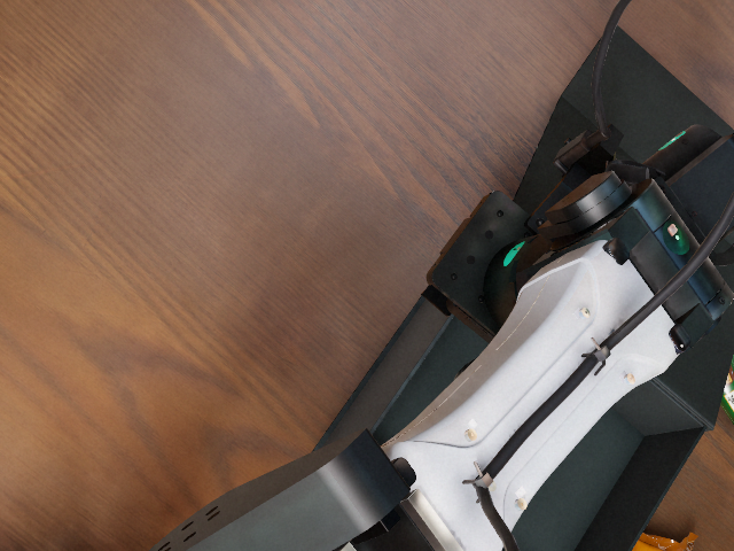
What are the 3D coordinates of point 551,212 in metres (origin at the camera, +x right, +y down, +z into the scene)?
(0.087, -0.029, 0.794)

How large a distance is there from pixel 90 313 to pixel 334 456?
0.507 meters

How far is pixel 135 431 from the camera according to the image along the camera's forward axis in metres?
1.086

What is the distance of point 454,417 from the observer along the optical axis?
0.657 metres

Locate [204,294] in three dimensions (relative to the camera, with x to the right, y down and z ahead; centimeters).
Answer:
(-10.8, 1.3, 111.8)

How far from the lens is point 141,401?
1.090 m

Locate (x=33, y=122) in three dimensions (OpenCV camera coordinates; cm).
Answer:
(-21.6, -9.9, 109.5)

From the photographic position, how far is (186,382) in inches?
43.43

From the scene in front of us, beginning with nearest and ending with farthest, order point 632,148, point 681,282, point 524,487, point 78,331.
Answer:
point 524,487, point 681,282, point 78,331, point 632,148

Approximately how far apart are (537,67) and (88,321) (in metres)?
0.387

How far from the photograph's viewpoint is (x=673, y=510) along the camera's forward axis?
48.01 inches

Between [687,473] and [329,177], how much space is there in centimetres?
34.1

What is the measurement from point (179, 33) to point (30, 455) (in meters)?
0.300

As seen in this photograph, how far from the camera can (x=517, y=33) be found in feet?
4.063

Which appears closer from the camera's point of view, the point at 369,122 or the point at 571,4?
the point at 369,122

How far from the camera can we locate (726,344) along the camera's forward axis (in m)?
1.204

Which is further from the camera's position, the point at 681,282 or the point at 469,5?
the point at 469,5

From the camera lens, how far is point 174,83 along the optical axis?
113.5 cm

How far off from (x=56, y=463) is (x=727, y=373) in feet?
1.538

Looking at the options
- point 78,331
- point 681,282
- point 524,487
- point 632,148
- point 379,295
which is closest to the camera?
point 524,487

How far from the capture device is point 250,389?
111.8 cm

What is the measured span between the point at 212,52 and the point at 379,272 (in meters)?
0.189

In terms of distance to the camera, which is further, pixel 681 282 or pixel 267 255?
pixel 267 255
